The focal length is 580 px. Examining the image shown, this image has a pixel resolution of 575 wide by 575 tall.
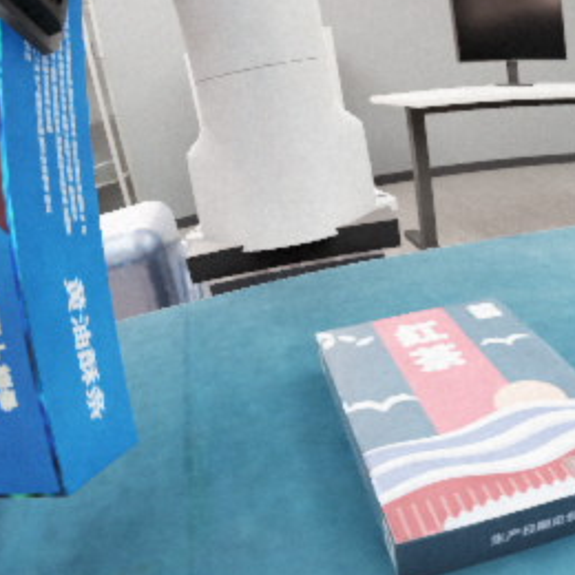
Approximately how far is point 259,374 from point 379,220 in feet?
0.672

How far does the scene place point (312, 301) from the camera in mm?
377

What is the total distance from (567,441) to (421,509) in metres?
0.058

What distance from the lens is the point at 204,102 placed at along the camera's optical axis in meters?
0.448

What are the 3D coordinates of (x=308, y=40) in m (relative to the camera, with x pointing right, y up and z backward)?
(0.012, 0.193, -0.425)

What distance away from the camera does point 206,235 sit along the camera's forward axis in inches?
19.49

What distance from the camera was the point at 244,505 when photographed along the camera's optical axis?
0.671 ft

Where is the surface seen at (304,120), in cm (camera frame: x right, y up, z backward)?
(1.1, 12.9, -43.6)

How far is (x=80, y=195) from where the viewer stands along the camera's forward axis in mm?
179

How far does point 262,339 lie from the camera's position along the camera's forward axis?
338 mm

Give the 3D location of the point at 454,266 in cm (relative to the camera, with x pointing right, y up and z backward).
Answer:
(11.5, 1.7, -39.3)

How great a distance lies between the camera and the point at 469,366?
0.747 ft

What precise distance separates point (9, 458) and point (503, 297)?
28.2cm

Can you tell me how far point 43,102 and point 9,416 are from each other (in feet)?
0.305

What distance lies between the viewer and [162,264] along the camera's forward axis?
1.965 feet

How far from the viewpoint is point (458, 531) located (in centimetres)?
14.8
